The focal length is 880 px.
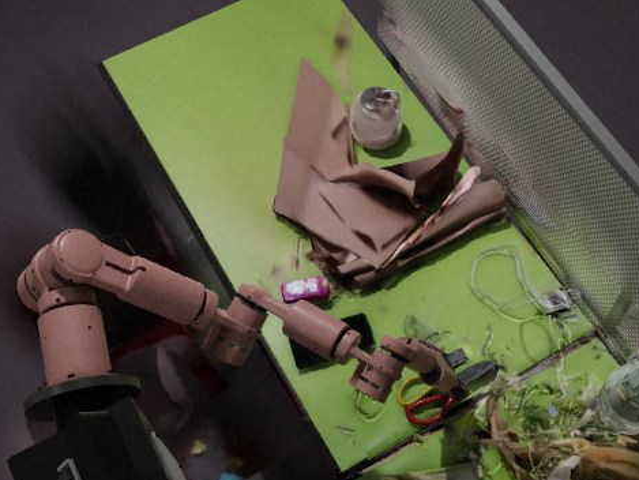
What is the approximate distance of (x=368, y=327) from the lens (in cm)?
178.0

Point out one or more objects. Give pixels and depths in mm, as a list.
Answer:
- dry husk leaf (540,452): 1607 mm
- orange husk (619,462): 1559 mm

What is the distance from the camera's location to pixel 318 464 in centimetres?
250.5

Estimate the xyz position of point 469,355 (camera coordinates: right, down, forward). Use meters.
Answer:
(0.303, 0.233, 1.752)

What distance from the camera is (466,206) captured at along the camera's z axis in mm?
1873

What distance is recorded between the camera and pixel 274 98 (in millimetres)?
2120

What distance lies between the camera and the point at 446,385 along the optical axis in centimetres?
155.4

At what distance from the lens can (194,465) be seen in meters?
2.53

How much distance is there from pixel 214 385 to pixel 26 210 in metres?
0.96

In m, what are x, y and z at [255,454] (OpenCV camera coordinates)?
(-0.185, 0.621, 2.533)

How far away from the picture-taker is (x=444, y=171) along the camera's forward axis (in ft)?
6.18

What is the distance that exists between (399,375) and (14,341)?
5.738 feet

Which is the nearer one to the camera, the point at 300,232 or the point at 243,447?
the point at 300,232

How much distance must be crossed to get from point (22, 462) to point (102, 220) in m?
1.87

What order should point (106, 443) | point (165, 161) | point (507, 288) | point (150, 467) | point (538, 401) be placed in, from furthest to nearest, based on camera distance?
point (165, 161) → point (507, 288) → point (538, 401) → point (150, 467) → point (106, 443)

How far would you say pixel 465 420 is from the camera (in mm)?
1687

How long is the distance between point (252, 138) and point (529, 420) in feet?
2.97

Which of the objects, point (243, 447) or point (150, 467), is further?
point (243, 447)
